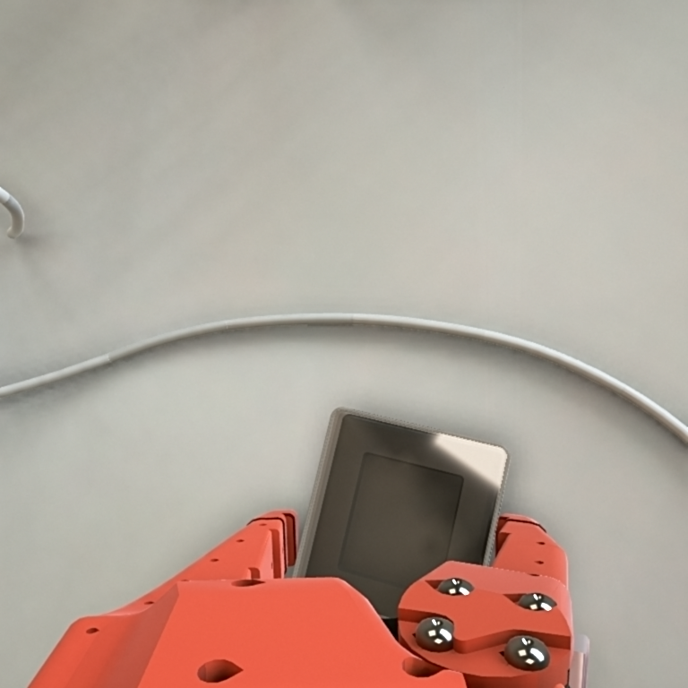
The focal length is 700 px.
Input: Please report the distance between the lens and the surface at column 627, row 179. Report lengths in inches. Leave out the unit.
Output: 7.4
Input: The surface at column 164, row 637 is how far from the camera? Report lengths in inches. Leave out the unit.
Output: 3.1
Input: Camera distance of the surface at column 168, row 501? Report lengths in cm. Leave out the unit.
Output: 20.0
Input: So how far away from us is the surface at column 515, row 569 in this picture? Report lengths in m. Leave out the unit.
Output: 0.125
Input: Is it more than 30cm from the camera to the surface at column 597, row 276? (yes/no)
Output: No
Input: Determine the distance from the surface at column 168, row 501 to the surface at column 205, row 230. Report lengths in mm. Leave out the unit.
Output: 80
